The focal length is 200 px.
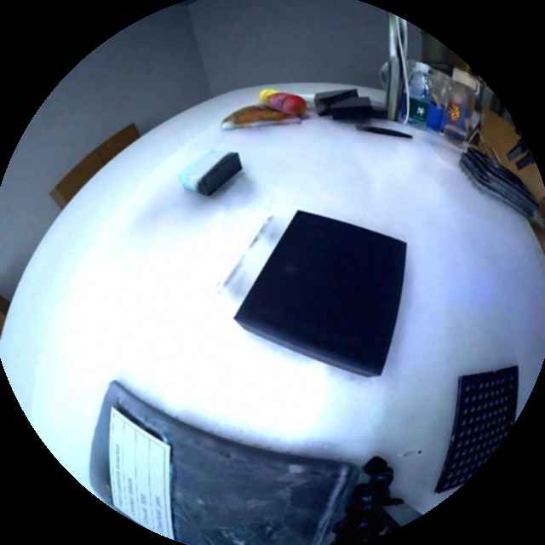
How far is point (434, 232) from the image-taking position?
125 mm

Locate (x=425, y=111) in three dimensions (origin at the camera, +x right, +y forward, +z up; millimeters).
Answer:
(345, 237, 364)

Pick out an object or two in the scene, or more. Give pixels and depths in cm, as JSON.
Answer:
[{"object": "brown snack packet", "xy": [258, 114], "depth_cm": 29.5}, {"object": "small box", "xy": [196, 176], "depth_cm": 16.8}, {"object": "black grid tray", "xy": [463, 381], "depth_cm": 6.4}, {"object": "clear bottle", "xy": [446, 133], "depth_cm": 23.8}, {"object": "black box", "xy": [349, 281], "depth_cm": 9.2}]

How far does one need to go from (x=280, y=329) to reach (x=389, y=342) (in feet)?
0.17

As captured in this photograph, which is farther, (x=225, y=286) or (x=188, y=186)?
(x=188, y=186)

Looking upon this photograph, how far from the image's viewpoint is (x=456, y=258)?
109 mm

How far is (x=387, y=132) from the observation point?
0.765 feet

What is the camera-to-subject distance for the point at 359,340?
77 mm

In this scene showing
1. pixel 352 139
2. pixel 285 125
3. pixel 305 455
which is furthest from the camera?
pixel 285 125

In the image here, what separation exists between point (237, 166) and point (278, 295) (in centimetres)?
16.9

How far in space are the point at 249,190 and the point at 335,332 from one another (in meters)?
0.15

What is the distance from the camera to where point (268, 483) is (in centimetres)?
5.4

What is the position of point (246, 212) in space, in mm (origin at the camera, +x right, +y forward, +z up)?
(-22, 161, 51)

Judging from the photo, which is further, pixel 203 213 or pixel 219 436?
pixel 203 213

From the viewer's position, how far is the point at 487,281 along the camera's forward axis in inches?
3.66

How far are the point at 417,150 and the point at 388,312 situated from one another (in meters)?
0.30

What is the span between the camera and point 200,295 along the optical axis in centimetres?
12.4

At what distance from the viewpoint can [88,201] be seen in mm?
300
